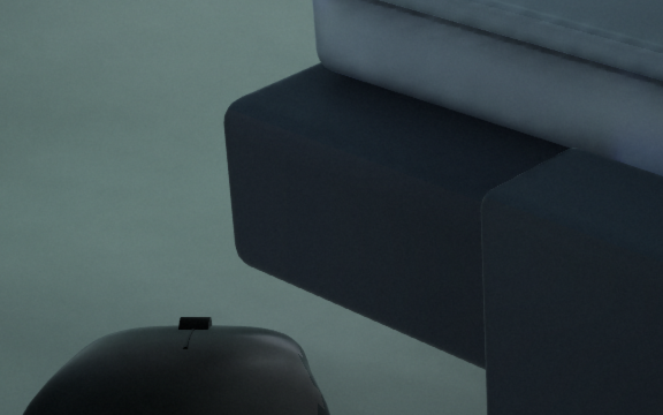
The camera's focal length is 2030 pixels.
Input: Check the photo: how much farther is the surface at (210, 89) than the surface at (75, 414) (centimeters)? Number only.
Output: 26.2
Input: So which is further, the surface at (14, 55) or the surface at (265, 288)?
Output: surface at (14, 55)
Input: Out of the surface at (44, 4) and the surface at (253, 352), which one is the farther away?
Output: surface at (44, 4)
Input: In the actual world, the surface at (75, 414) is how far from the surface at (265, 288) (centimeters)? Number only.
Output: 13.0
